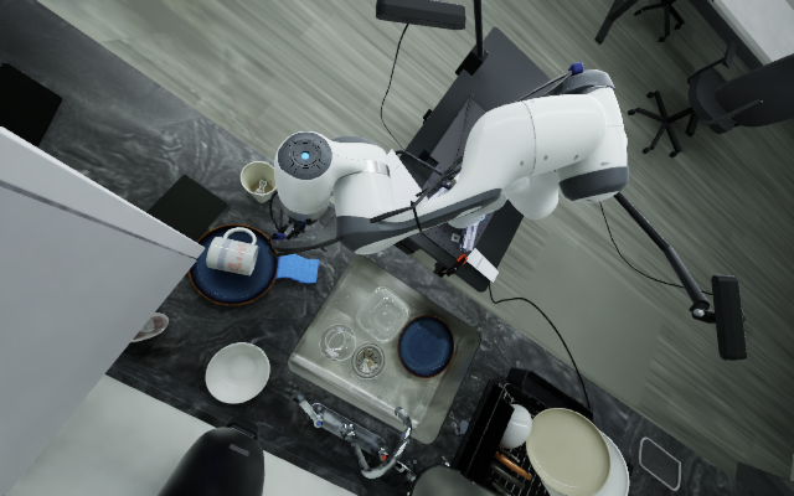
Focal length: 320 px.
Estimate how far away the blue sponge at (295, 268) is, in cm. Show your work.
Physical size ~ 10.9 cm
Opposite edges: (278, 265), (317, 272)
Size in pixels = sqrt((317 - 278)**2 + (272 - 265)**2) = 40 px
Distance from the camera = focal length * physical size / size in pixels = 320 * 10.9 / 40 = 87.2 cm
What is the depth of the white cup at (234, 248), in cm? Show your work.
Physical size ~ 12.1 cm
Opposite edges: (211, 244), (258, 254)
Size in pixels = sqrt((258 - 211)**2 + (254 - 244)**2) = 48 px
Distance from the camera = focal length * physical size / size in pixels = 320 * 12.1 / 48 = 80.7 cm
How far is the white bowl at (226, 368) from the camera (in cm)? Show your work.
Physical size ~ 14.5 cm
Opposite edges: (217, 352), (257, 393)
Size in pixels = sqrt((257 - 217)**2 + (393 - 352)**2) = 57 px
Distance from the camera = focal length * physical size / size in pixels = 320 * 14.5 / 57 = 81.4 cm
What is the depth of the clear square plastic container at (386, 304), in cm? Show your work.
Physical size ~ 16.4 cm
Opposite edges: (368, 333), (398, 296)
Size in pixels = sqrt((398 - 368)**2 + (333 - 296)**2) = 48 px
Distance from the camera = focal length * physical size / size in pixels = 320 * 16.4 / 48 = 109.3 cm
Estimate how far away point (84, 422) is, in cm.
50.9
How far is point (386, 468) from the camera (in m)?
0.637
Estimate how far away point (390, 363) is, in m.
1.121
